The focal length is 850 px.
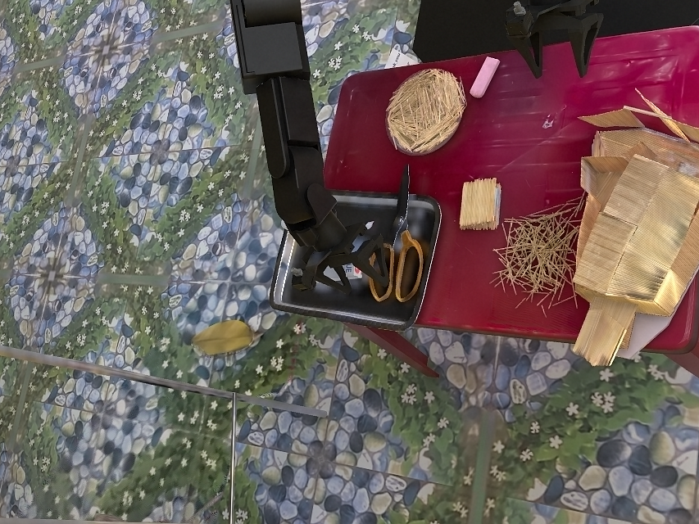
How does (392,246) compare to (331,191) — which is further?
(331,191)

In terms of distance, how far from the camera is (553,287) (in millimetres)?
1199

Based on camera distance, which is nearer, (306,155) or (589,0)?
(589,0)

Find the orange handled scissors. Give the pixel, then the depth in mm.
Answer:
(397, 226), 1362 mm

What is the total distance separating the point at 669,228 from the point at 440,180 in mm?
416

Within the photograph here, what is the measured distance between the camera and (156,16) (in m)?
2.830

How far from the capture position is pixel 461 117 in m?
1.367

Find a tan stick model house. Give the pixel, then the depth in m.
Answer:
(646,238), 1.035 m

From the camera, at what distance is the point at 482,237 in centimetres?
128.7

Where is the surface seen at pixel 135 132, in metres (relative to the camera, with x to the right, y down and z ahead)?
(-0.688, -0.418, 2.730)

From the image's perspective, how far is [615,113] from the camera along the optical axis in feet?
3.733

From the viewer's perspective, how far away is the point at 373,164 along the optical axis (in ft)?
4.754

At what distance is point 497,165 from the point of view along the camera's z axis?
1305 mm

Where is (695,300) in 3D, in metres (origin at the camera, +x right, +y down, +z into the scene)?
(0.438, 0.048, 1.087)

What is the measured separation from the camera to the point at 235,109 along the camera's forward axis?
2.472m

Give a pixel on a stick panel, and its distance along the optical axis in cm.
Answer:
[480,209], 128.7 cm

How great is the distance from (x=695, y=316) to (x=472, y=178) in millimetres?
397

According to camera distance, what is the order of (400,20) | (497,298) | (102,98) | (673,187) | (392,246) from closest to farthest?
(673,187) < (497,298) < (392,246) < (400,20) < (102,98)

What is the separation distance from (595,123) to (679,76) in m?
0.127

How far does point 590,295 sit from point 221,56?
176.0cm
